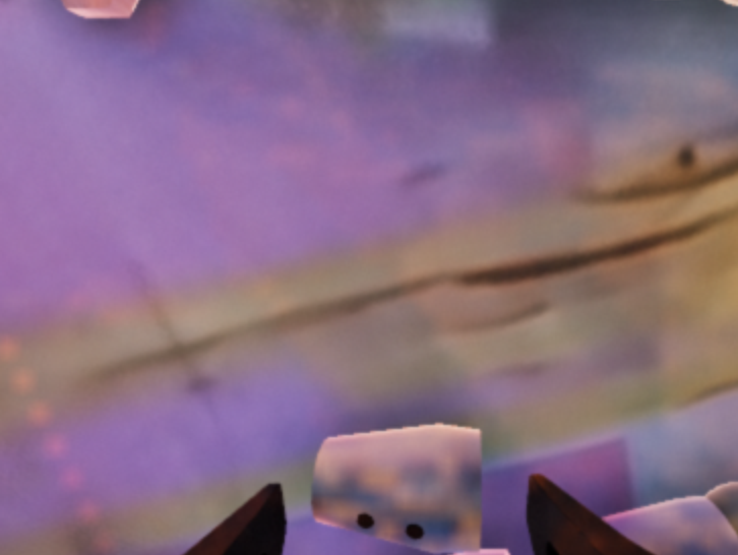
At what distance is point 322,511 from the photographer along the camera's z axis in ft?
0.351

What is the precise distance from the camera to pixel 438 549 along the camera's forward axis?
99 millimetres

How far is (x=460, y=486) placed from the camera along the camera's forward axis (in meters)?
0.096

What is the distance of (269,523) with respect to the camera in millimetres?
97
